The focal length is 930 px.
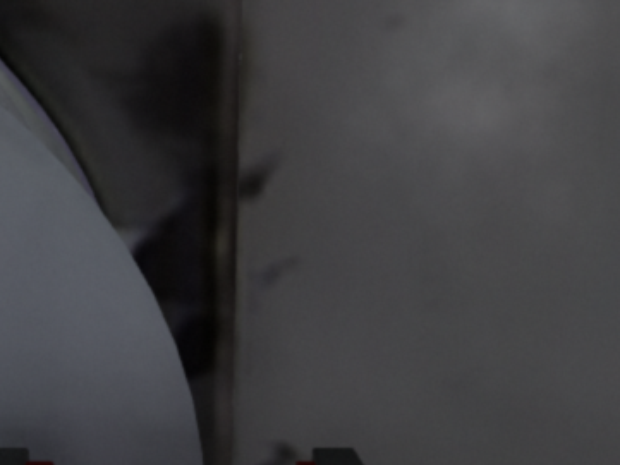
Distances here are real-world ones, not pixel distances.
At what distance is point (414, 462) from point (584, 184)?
5.2 cm

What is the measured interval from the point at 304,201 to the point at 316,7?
2.9 cm

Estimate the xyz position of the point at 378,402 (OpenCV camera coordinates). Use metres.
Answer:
(0.011, 0.028, 0.152)

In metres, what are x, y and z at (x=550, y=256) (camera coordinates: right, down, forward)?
(0.037, 0.004, 0.151)

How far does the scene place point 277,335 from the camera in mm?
148

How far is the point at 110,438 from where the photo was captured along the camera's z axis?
11.3 centimetres

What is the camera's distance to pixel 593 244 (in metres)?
0.152

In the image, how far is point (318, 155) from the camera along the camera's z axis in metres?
0.143

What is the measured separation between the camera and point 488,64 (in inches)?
5.68

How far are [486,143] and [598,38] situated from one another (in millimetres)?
22

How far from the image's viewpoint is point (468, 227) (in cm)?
14.9

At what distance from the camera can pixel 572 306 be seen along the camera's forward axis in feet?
0.504

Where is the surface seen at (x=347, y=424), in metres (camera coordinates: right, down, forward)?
(0.006, 0.032, 0.152)

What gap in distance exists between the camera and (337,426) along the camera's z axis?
0.499 ft

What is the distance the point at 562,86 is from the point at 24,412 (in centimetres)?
9.2

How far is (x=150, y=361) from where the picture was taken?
11.2 cm
